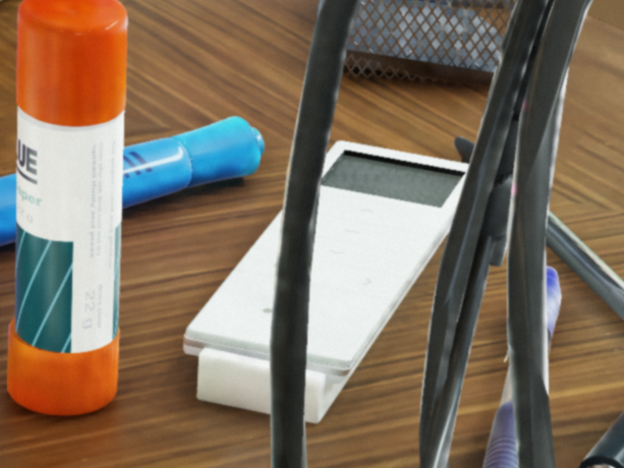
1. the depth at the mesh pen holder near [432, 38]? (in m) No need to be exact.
1.04m
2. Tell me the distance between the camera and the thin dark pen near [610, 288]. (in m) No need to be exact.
0.88m
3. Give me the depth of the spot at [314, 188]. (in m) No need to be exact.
0.41m
